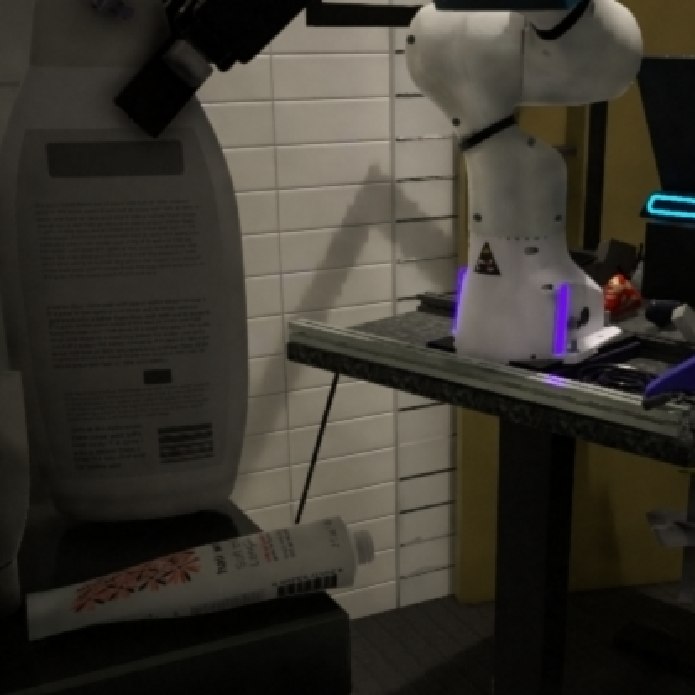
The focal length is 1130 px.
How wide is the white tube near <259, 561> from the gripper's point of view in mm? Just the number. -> 26
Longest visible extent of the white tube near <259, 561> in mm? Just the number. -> 137
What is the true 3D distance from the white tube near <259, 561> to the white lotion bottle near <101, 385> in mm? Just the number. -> 119
